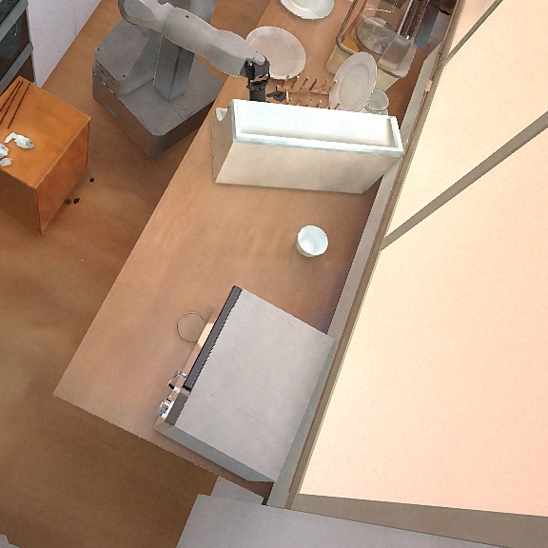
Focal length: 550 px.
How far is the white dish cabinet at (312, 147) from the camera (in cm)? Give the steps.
Actual size: about 62.9 cm
Edges: (212, 140), (399, 154)
Size in the image = sqrt((399 - 212)^2 + (154 - 140)^2) = 188 px
Depth = focal length * actual size / size in the image = 550 * 62.9 / 188 = 184.0 cm
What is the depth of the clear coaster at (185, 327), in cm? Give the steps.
Actual size: about 9.5 cm
Edges: (183, 339), (196, 313)
Size in the image = sqrt((196 - 183)^2 + (339 - 313)^2) = 29 px
Depth = focal length * actual size / size in the image = 550 * 9.5 / 29 = 180.2 cm
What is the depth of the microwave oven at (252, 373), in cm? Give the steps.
Actual size: about 46.1 cm
Edges: (206, 458), (286, 313)
Size in the image = sqrt((286 - 206)^2 + (458 - 313)^2) = 166 px
Depth = focal length * actual size / size in the image = 550 * 46.1 / 166 = 152.7 cm
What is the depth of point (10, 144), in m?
2.187
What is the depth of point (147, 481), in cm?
232.9
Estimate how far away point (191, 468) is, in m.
2.383
